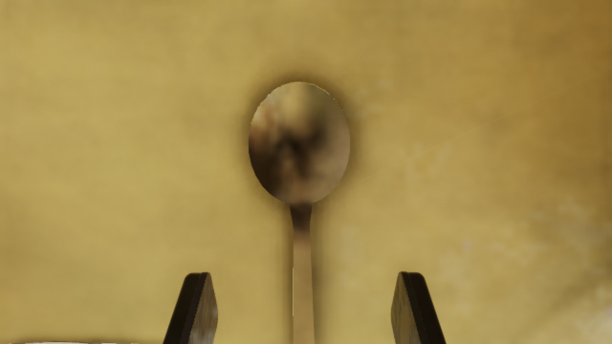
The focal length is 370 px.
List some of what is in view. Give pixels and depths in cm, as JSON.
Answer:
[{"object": "utensil", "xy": [318, 138], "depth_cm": 12.8}]

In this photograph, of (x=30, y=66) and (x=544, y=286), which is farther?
(x=544, y=286)

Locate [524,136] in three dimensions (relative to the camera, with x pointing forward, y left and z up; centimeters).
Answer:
(13.5, -7.9, 1.3)

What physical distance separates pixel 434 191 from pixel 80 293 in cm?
14.8

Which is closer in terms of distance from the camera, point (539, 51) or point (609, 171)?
point (539, 51)

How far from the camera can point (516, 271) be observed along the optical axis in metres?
0.16

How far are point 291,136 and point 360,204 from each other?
0.128 ft

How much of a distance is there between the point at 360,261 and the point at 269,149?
6.3 cm

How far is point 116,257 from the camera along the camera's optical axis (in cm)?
14.7

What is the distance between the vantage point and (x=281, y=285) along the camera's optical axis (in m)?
0.16

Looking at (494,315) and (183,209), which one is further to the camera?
(494,315)

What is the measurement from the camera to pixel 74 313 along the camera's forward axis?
158mm

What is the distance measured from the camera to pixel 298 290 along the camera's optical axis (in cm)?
14.9

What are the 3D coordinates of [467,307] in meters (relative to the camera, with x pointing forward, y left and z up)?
(0.169, -0.073, -0.061)

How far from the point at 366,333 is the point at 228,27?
0.467 ft

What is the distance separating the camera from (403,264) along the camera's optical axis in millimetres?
157

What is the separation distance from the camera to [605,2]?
4.63 inches

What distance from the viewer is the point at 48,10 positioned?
110mm
